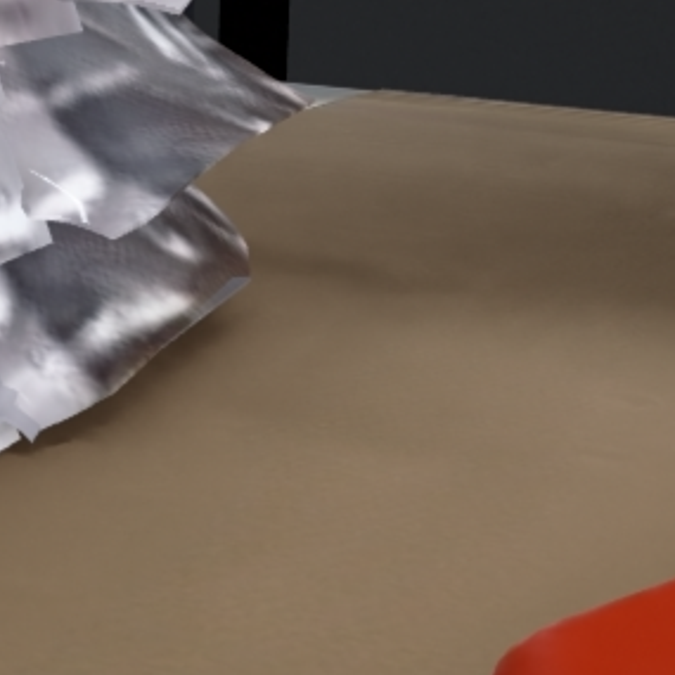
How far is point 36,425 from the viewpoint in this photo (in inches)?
6.77

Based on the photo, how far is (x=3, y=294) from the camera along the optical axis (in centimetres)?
17.8

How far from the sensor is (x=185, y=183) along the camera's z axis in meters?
0.18

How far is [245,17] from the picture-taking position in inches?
43.31

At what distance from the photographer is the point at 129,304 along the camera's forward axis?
195 mm

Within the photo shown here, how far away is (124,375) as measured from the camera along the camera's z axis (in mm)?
183

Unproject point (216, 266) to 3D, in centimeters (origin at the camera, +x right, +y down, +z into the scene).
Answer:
(-1.8, -1.1, 21.6)

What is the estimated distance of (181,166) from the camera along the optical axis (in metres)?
0.18

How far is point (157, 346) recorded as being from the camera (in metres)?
0.19

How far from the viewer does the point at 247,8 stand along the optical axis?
1097 millimetres
